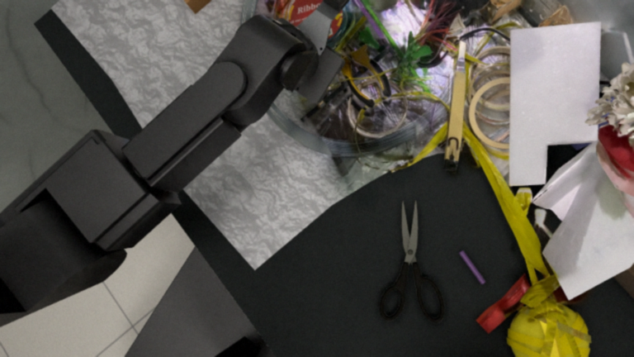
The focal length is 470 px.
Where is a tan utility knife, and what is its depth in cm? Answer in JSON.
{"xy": [456, 123], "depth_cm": 65.1}
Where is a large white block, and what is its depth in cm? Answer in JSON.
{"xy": [572, 64], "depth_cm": 55.8}
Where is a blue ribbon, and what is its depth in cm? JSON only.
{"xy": [339, 39], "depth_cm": 68.7}
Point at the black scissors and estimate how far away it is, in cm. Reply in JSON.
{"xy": [409, 245], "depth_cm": 64.6}
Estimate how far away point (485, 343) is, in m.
0.62
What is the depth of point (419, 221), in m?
0.66
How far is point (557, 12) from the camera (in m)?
0.61
